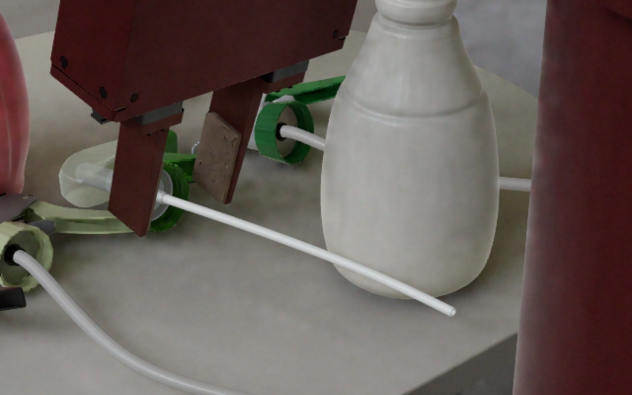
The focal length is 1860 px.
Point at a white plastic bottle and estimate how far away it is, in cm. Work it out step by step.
Position in the image: (407, 98)
Edge pixels: (323, 148), (497, 148)
Span in pixels = 497 - 323 = 174 px
Real span ≈ 7.5 cm
Depth = focal length × real span / span in pixels = 1860 × 7.5 / 174 = 80.2 cm
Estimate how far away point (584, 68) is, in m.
0.40
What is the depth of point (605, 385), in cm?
41.8
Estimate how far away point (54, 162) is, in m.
0.93
